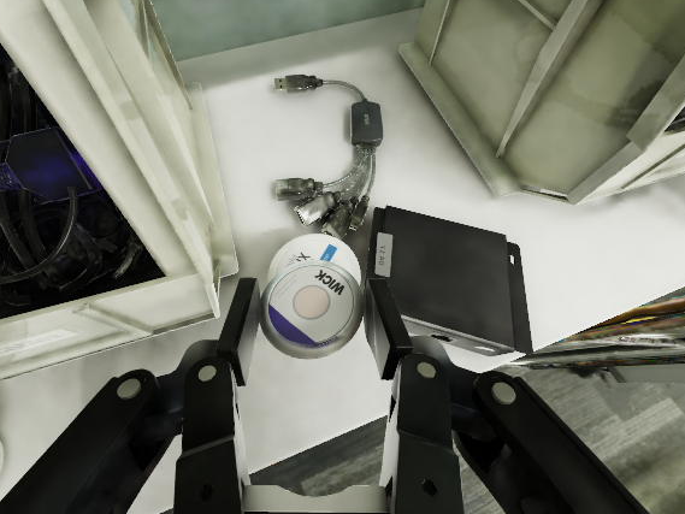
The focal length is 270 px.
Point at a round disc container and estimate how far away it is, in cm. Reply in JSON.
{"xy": [311, 315], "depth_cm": 11.3}
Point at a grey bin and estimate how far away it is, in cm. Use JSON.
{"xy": [165, 148], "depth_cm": 14.9}
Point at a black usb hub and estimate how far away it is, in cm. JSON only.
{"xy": [346, 216], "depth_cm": 21.5}
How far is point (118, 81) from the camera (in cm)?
6.8
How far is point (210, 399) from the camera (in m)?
0.072
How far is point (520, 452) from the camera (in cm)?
6.3
